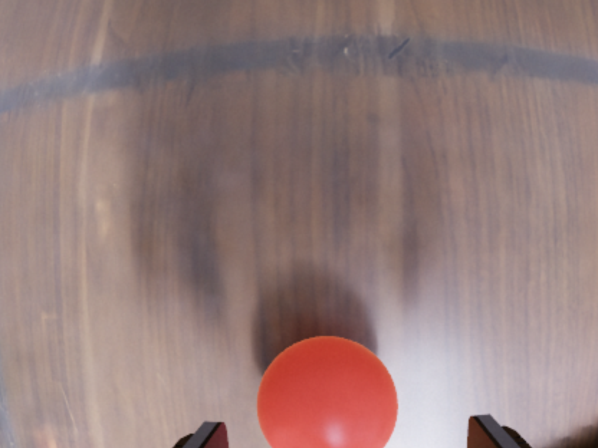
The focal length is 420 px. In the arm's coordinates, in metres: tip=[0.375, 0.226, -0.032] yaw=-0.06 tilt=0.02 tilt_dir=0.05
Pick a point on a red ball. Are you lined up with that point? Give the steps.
Red ball: pixel (306, 398)
Where the gripper would land: (347, 433)
Offset right in the image ≈ -0.014 m
Offset up in the image ≈ 0.013 m
Image right, in the arm's axes = (cos(yaw), sin(yaw)) = (cos(-0.06), sin(-0.06)) = (0.998, -0.060)
Image up, in the arm's axes = (-sin(yaw), cos(yaw)) = (0.060, 0.998)
Move = offset right × image right + offset up × image up = -0.014 × (0.998, -0.060) + 0.013 × (0.060, 0.998) = (-0.013, 0.014) m
Target = tip + move = (0.375, 0.226) + (-0.013, 0.014) = (0.362, 0.240) m
Distance to move = √((-0.013)² + 0.014²) = 0.019 m
Lined up (within 0.02 m)? 0.019 < 0.02, so yes
